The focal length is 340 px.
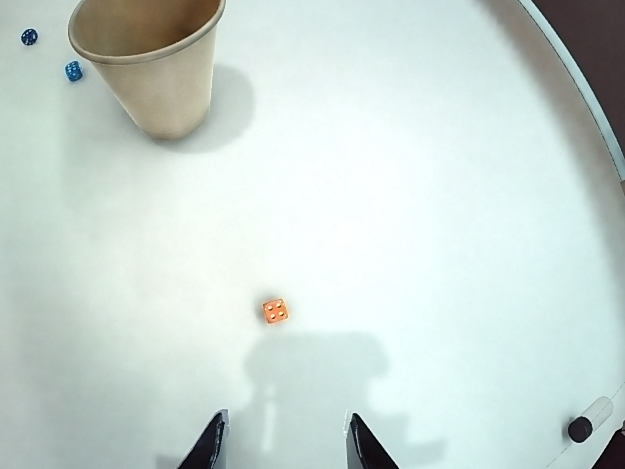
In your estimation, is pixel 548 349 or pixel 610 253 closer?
pixel 548 349

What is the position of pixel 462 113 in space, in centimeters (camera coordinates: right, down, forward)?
(12.9, -10.1, 26.0)

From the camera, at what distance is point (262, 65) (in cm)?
23.0

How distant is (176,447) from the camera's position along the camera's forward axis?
16.3 cm

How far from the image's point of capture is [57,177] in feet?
0.59

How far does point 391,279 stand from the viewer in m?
0.21

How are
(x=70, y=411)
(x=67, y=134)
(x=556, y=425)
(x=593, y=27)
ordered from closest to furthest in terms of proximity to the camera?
1. (x=70, y=411)
2. (x=67, y=134)
3. (x=556, y=425)
4. (x=593, y=27)

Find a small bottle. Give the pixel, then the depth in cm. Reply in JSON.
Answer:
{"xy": [604, 403], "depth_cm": 21.2}

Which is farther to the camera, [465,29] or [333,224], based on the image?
[465,29]

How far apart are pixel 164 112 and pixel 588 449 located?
467 mm

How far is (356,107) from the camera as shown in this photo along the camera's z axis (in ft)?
0.78

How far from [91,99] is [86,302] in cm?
14.5

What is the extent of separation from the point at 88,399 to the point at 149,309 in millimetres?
72

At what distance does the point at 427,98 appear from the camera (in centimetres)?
25.5

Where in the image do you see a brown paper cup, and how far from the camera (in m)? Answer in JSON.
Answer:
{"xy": [144, 18], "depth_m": 0.156}

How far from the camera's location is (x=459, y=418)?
20.2 cm

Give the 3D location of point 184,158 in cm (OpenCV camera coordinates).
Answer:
(-8.1, -4.8, 20.3)

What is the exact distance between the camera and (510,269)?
0.774 feet

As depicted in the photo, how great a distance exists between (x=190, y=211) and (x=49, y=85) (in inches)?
6.52
